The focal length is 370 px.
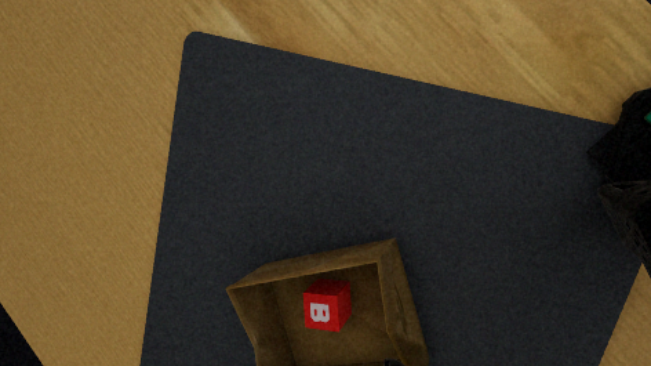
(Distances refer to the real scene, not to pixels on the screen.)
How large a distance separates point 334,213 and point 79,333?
14.50 inches

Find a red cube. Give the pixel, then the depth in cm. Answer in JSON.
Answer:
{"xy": [317, 299], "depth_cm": 29.5}

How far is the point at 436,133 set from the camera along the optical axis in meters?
0.269

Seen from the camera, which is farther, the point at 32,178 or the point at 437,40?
the point at 32,178

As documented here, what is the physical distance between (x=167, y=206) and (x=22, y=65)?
0.244 meters

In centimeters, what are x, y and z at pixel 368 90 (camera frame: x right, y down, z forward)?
(3.5, -7.2, 28.5)

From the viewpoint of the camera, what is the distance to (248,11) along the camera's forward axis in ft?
1.049

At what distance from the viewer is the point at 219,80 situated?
1.112 feet

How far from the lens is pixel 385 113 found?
0.283 metres

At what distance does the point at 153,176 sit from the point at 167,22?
5.83 inches

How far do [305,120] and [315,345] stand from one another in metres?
0.199

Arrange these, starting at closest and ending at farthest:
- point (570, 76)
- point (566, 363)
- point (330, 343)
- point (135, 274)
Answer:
point (570, 76) < point (566, 363) < point (330, 343) < point (135, 274)

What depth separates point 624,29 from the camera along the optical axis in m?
0.215

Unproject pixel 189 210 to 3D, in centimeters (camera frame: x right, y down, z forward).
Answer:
(-12.9, 2.6, 37.6)

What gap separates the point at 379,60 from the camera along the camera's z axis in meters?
0.281

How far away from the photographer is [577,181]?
0.775 ft

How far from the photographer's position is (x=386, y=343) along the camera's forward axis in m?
0.311
